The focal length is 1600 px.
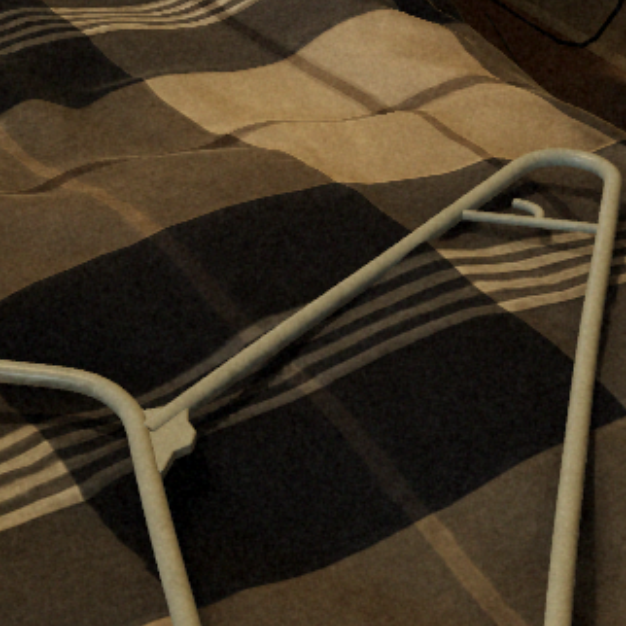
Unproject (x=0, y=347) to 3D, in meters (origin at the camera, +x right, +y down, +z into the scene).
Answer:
(-0.103, 0.011, 0.535)

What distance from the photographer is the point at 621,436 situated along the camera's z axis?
19.15 inches

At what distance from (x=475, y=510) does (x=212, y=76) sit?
321 mm

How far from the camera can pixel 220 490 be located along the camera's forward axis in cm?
47.8

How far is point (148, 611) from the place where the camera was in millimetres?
432

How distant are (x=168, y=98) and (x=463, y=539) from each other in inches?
12.27

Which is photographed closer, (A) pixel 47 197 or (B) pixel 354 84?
(A) pixel 47 197

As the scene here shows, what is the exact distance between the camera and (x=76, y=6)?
79.8cm

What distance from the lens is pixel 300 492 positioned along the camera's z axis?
1.563 feet

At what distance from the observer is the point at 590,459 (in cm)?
47.9

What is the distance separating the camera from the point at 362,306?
1.765 ft

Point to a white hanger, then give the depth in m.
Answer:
[166, 442], 0.470 m

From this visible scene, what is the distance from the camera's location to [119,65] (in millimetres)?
738

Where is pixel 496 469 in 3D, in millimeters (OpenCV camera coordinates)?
(55, 47, 475)

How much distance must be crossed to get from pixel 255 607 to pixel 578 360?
0.451 feet

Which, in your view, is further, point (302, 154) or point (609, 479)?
point (302, 154)

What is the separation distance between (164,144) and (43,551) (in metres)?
0.250

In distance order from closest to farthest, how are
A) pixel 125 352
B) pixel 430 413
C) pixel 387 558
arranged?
pixel 387 558
pixel 430 413
pixel 125 352
